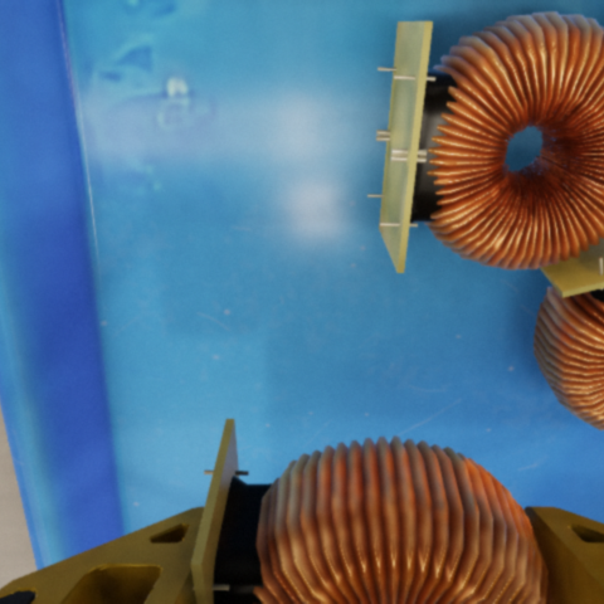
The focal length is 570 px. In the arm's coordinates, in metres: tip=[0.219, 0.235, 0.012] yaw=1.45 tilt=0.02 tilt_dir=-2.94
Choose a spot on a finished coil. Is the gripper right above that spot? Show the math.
Finished coil: at (520, 87)
Going straight down, the gripper lands at: (355, 349)
Gap right in the picture ≈ 0.029 m
Gap up in the picture ≈ 0.076 m
Picture right, in the arm's axes = (cos(yaw), sin(yaw)) = (cos(1.45), sin(1.45)) = (0.121, 0.993)
Picture up, in the arm's axes = (-sin(yaw), cos(yaw)) = (-0.993, 0.121)
Move = gap right · picture right + gap up · picture up = 0.029 · (0.121, 0.993) + 0.076 · (-0.993, 0.121) = (-0.072, 0.038) m
Target = tip + move = (0.219, 0.235) + (-0.072, 0.038) = (0.147, 0.273) m
Distance to move = √((-0.072)² + 0.038²) = 0.081 m
Lined up (within 0.02 m)? 0.081 ≥ 0.02, so no
